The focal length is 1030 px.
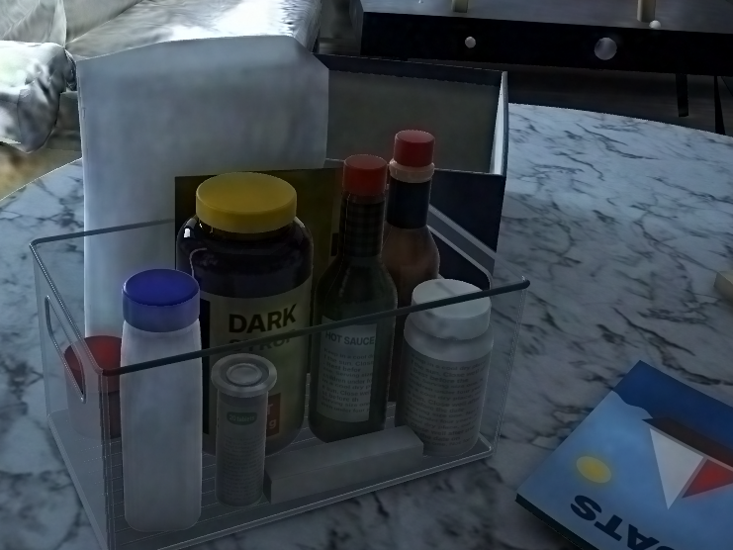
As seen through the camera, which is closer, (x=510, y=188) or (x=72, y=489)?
(x=72, y=489)

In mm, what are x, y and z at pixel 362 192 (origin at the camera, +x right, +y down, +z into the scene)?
(-2, -45, 561)

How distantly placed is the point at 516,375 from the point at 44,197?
18.41 inches

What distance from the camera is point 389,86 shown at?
3.273ft

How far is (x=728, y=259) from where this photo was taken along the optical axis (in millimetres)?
919

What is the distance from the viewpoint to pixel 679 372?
0.748m

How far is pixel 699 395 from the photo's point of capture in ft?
2.301

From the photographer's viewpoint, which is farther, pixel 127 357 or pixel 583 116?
pixel 583 116

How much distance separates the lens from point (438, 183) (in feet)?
2.454

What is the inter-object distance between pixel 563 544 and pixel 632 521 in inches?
1.60

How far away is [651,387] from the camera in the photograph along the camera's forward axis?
698 mm

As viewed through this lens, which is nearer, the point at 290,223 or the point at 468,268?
the point at 290,223

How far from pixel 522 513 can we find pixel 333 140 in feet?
1.709

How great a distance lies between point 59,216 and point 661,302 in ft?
1.692

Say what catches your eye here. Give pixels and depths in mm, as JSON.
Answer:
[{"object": "blue book", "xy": [667, 490], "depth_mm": 612}, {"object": "container", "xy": [243, 458], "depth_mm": 538}, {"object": "wooden block", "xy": [726, 283], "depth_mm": 852}]

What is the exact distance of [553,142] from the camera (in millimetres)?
1150

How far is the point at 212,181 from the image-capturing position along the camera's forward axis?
573 mm

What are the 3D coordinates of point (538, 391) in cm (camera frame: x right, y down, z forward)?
(11.8, 7.9, 71.2)
